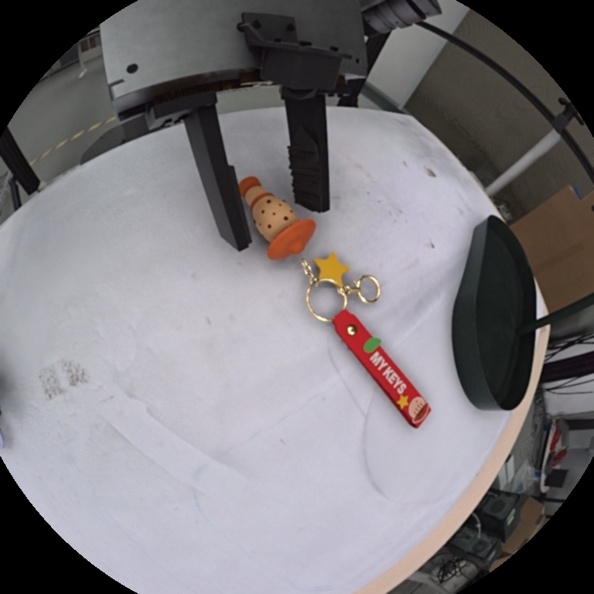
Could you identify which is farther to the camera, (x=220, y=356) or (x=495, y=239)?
(x=495, y=239)

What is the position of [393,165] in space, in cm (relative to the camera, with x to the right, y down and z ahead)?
(12.4, -17.0, 24.8)

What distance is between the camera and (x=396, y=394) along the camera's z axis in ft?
0.459

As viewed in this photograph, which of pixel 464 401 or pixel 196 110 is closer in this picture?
pixel 196 110

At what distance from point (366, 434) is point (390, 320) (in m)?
0.087

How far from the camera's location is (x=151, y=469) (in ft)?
0.313

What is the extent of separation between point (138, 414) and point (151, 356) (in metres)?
0.039

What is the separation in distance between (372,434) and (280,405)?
70 mm

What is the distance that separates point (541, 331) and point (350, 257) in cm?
49.1

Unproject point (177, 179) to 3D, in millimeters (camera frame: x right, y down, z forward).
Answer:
(-104, -102, 165)

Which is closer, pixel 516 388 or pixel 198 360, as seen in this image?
pixel 198 360

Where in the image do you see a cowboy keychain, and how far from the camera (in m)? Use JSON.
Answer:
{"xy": [332, 268], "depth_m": 0.159}

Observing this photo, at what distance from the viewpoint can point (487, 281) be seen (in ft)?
0.740

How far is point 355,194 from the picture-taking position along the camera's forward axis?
20.6cm

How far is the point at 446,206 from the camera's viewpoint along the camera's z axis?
25.3 centimetres

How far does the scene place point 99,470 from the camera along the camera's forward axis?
82 millimetres

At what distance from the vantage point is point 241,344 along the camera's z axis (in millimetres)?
138

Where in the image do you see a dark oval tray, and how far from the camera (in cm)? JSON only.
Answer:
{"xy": [479, 311], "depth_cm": 20.3}

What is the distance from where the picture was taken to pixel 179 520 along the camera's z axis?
8.6 centimetres
